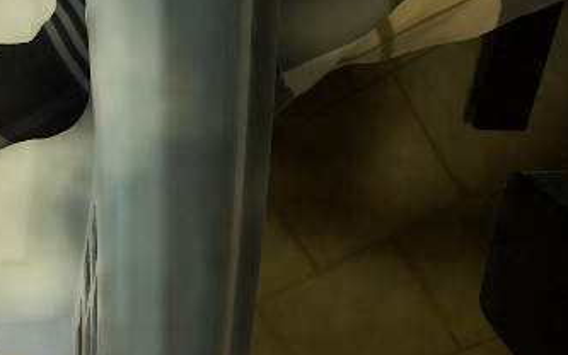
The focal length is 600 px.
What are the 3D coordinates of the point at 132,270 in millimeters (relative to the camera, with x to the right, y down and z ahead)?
(-23, 14, 87)

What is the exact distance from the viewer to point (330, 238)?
4.013 ft

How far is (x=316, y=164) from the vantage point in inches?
45.15

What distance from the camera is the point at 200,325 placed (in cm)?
9.4

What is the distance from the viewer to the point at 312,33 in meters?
0.361

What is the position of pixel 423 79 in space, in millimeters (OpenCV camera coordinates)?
(229, -172, 1093)

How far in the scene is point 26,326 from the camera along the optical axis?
1.258 ft

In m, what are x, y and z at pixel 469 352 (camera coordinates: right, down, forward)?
(0.363, 0.353, 1.384)

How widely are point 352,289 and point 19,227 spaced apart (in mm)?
981

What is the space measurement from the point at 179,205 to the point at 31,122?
0.925 feet

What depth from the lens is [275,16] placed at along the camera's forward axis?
9.6cm

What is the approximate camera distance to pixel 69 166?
356 millimetres

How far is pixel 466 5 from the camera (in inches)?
17.08

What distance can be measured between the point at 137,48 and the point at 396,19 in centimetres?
35.2

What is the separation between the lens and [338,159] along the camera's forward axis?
1.147 m
